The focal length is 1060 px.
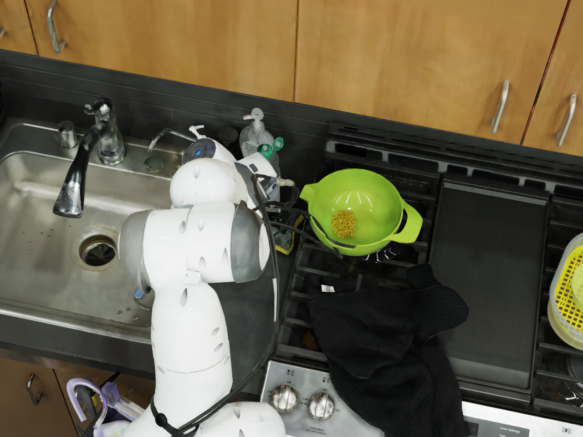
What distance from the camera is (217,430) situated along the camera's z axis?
62.57 inches

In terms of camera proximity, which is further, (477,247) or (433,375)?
(477,247)

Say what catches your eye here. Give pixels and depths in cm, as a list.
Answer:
- sink faucet (111, 156): 234.6 cm
- stove grate (298, 296): 207.4 cm
- yellow strainer insert (580, 248): 211.7 cm
- green colander bowl (380, 200): 216.3 cm
- black cloth (379, 366): 195.1 cm
- stove knob (323, 408): 195.5 cm

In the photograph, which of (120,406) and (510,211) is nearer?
(120,406)

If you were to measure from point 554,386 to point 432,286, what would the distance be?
0.317m

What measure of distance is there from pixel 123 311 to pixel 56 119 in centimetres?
47.7

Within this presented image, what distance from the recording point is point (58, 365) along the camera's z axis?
2.231m

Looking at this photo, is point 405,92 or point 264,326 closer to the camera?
point 405,92

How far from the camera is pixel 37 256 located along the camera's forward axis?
2.386 m

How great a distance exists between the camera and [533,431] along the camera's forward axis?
6.451ft

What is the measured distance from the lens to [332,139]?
2286mm

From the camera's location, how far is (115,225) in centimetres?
243.8

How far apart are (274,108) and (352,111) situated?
529 mm

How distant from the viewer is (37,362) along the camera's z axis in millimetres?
2242

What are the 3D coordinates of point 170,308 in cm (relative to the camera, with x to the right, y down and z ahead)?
(-16.5, 12.3, 144.9)

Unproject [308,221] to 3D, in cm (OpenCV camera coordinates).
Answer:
(3.4, 0.6, 219.7)

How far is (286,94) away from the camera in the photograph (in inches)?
71.30

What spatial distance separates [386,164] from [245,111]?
0.339m
